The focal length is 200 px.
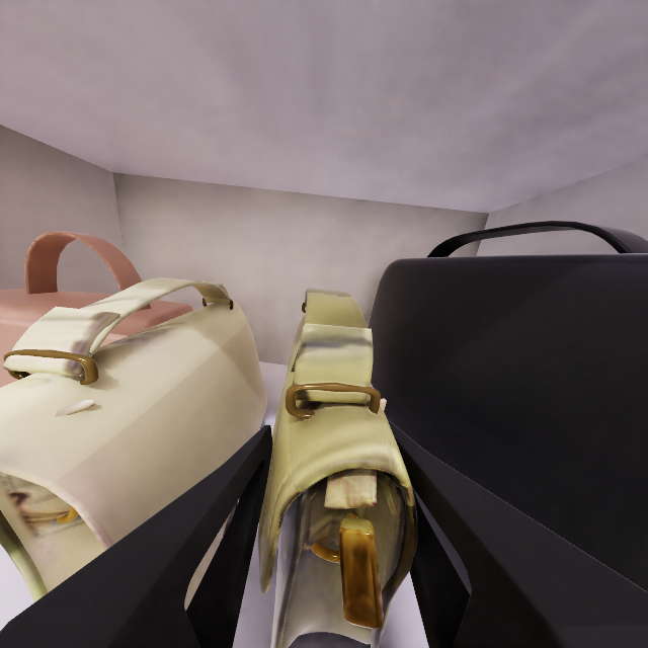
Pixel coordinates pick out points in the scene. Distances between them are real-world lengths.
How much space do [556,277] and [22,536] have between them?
252 millimetres

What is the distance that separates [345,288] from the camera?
1.196 feet

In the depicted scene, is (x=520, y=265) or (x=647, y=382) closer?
(x=647, y=382)

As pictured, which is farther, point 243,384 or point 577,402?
point 243,384

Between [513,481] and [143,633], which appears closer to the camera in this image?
[143,633]

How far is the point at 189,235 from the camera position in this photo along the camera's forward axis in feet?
1.17

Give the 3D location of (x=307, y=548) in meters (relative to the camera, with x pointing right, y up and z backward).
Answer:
(-0.006, -0.084, -0.076)

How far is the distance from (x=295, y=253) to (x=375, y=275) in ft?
0.48

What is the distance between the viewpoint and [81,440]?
74mm

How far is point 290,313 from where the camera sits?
384mm

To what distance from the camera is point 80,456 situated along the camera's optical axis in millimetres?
72

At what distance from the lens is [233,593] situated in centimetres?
6.3

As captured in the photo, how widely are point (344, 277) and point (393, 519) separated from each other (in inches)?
12.87

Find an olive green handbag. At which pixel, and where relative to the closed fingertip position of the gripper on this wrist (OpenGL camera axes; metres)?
(372, 525), offset (0.012, 0.004, 0.053)

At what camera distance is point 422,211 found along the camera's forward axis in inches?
12.78

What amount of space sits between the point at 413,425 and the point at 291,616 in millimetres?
125

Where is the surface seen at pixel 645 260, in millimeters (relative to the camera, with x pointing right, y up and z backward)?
(117, 23, -73)

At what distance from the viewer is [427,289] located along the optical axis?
17.7cm
